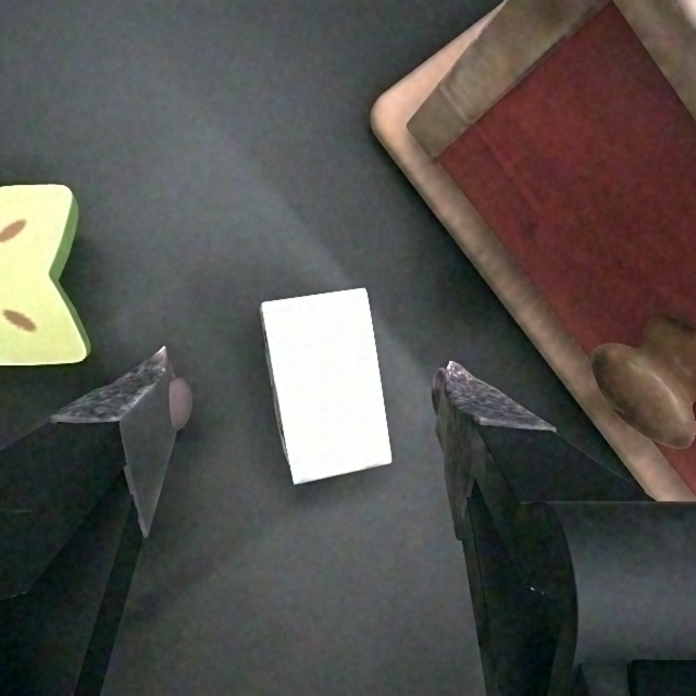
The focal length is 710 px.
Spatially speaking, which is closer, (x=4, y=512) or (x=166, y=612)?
(x=4, y=512)

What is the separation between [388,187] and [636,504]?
0.382 ft

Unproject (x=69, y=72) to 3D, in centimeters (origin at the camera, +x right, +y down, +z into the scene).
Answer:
(-6.5, -6.4, 16.3)

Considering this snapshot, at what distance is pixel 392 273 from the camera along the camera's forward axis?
177mm

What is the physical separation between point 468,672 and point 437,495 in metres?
0.048

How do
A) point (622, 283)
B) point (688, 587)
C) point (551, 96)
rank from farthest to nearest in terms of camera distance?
point (622, 283) > point (551, 96) > point (688, 587)

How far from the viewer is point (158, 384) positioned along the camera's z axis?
128 mm

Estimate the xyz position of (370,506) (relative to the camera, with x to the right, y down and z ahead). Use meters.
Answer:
(0.006, 0.040, 0.178)

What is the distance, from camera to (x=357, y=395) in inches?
5.52

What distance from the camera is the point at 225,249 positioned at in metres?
0.170

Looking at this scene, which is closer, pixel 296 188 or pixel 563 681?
pixel 563 681

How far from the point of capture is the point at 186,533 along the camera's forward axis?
0.172 meters

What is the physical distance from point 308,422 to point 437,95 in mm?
69

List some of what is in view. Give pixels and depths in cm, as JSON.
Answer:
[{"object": "white box", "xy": [319, 349], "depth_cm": 13.9}]

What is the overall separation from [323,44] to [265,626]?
14.4 centimetres

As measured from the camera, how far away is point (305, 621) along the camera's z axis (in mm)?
177

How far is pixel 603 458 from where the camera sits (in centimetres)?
18.7

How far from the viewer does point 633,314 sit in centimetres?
13.7
